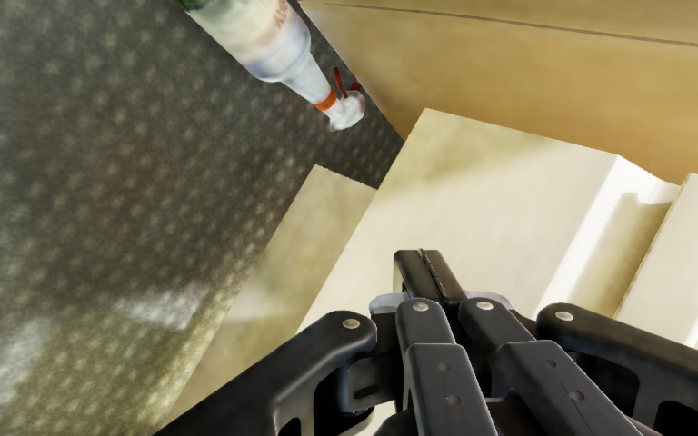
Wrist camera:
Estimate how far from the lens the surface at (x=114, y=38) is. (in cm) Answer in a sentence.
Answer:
Along the camera's viewing axis, the surface at (x=114, y=38) is 50.4cm out.
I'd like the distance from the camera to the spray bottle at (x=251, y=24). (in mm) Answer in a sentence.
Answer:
The depth of the spray bottle at (x=251, y=24) is 513mm.
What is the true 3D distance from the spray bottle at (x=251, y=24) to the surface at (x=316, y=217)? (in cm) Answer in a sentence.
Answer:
The actual distance between the spray bottle at (x=251, y=24) and the surface at (x=316, y=217) is close to 22.2cm.
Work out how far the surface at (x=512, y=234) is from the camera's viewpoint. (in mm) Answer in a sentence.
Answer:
The estimated depth of the surface at (x=512, y=234) from the camera is 203mm.
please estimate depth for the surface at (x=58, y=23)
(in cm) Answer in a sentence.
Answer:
The distance from the camera to the surface at (x=58, y=23) is 46.7cm.
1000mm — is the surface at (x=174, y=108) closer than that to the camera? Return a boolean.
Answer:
True
